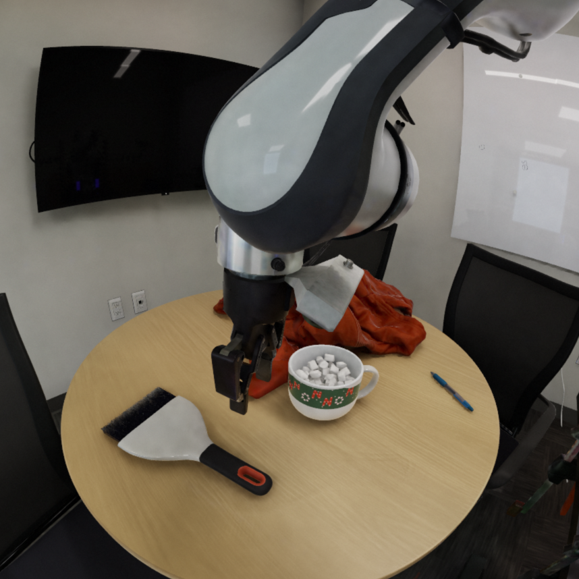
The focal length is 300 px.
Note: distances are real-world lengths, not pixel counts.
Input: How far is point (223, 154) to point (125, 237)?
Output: Best guess: 146.7 centimeters.
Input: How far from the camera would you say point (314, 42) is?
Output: Somewhere near 10.7 centimeters.
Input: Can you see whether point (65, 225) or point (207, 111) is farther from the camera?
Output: Point (207, 111) is more distant.
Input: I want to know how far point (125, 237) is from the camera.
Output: Maybe 134.9 centimeters.
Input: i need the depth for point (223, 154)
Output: 13.1 centimeters.
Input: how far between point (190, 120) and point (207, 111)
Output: Straight line: 10.4 centimeters.
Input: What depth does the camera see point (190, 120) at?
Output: About 125.2 centimeters.
